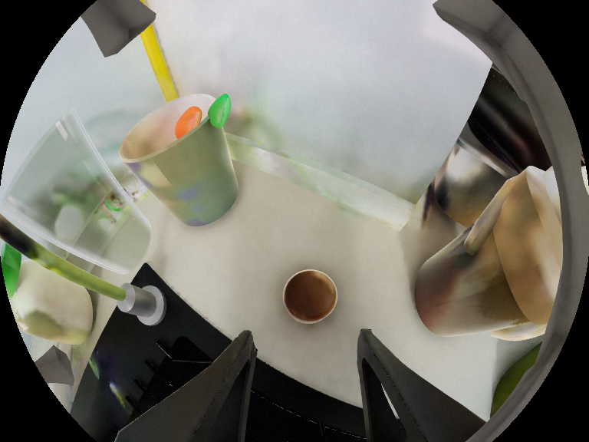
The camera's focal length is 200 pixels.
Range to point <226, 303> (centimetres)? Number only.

13.6

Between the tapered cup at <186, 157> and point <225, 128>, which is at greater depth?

point <225, 128>

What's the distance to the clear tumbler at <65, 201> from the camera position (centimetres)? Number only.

6.5

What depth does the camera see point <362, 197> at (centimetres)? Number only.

15.5

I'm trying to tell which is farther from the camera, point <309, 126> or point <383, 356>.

point <309, 126>

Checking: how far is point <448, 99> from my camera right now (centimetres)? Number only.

6.9

